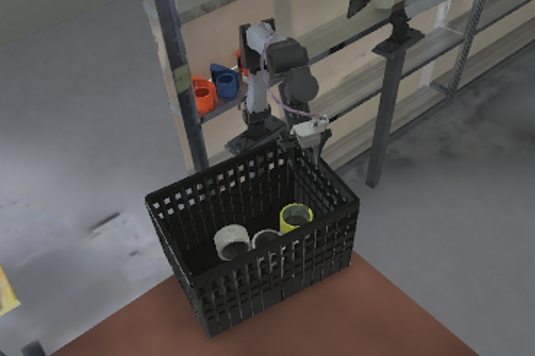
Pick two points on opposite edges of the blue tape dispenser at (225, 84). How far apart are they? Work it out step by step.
Real span ≈ 12.7 cm
Edges: (223, 66), (227, 98)
Span in pixels = √((227 − 223)² + (98 − 66)²) = 32 px
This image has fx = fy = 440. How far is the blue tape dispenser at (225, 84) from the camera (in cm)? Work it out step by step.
Distance from the camera = focal length × real span ÷ span in pixels = 440 × 12.7 ÷ 32 = 174.6 cm
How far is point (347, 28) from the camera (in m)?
1.95
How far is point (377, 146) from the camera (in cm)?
222.9
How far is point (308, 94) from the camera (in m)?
0.89
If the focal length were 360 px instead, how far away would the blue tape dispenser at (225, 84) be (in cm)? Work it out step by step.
Distance from the camera = focal length × real span ÷ span in pixels = 360 × 12.7 ÷ 32 = 142.9 cm
